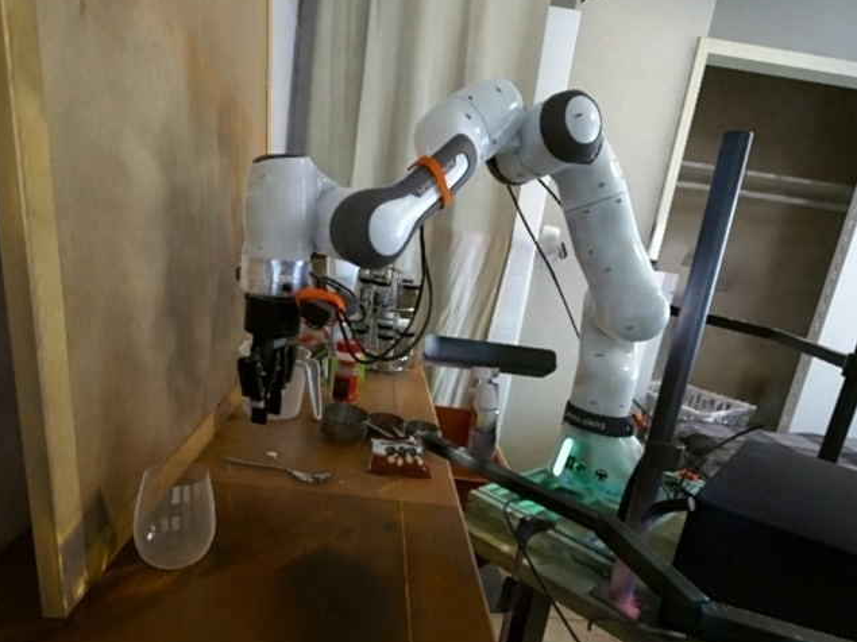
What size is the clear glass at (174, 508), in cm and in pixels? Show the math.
Physical span ~ 11.0 cm
Edge pixels: (174, 461), (174, 569)
Apparent span = 569 - 461 = 108 px
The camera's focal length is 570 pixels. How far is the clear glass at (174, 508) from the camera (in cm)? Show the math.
Depth = focal length * physical span / apparent span = 570 * 11.0 / 108 = 58.1 cm
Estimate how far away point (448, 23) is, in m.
1.97
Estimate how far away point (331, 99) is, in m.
1.99
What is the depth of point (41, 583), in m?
0.49
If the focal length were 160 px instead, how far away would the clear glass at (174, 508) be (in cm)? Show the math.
Depth = focal length * physical span / apparent span = 160 * 11.0 / 108 = 16.3 cm
